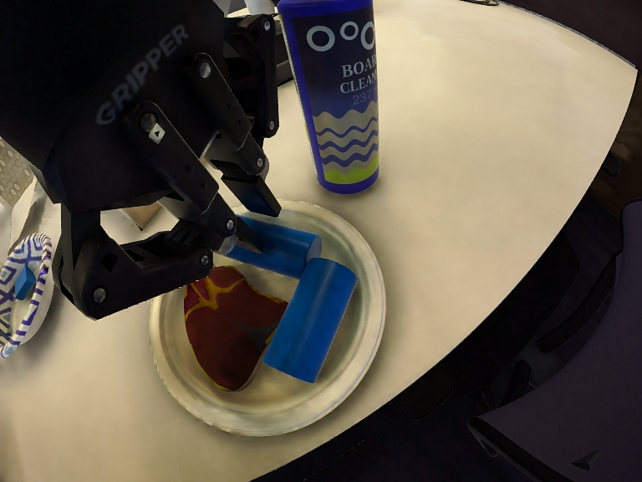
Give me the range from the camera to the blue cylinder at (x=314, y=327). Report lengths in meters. 0.130 m.
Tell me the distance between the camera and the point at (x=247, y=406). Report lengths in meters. 0.132 m.
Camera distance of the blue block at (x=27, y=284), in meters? 0.201 m.
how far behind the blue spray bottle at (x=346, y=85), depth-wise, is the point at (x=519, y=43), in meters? 0.247 m.
